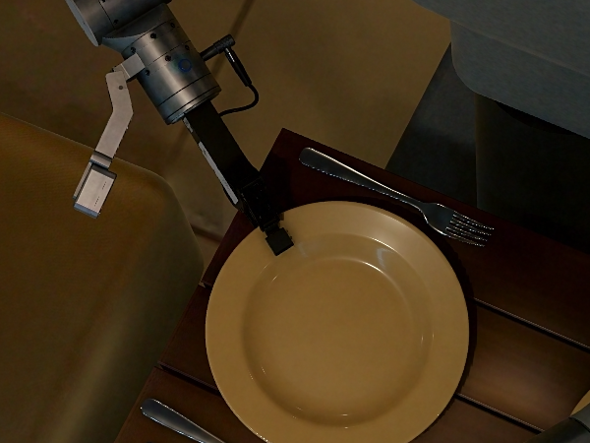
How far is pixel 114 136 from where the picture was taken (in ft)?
4.793

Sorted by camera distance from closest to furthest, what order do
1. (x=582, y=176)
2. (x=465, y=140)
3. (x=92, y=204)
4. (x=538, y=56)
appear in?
1. (x=538, y=56)
2. (x=92, y=204)
3. (x=582, y=176)
4. (x=465, y=140)

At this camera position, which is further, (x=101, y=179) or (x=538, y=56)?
(x=101, y=179)

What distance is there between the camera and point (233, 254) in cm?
147.8

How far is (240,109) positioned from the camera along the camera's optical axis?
5.017 feet

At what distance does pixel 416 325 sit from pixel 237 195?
0.194m

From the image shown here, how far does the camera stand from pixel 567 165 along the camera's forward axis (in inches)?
59.96

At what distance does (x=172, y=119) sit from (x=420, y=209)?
9.52 inches

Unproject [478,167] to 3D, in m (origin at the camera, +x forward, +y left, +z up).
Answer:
(1.701, -0.183, 0.053)

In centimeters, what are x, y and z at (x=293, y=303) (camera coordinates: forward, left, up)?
(148.8, 0.1, -7.2)

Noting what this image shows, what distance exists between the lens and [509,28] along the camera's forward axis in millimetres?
1280

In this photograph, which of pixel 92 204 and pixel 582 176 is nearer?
pixel 92 204

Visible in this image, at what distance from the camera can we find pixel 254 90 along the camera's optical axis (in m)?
1.498

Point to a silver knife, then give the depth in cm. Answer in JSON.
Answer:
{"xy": [176, 423], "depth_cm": 149.5}

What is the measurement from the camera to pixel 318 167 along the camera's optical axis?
1570 mm

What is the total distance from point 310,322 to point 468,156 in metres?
0.661

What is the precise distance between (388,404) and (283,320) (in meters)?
0.117

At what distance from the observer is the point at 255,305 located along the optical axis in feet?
4.869
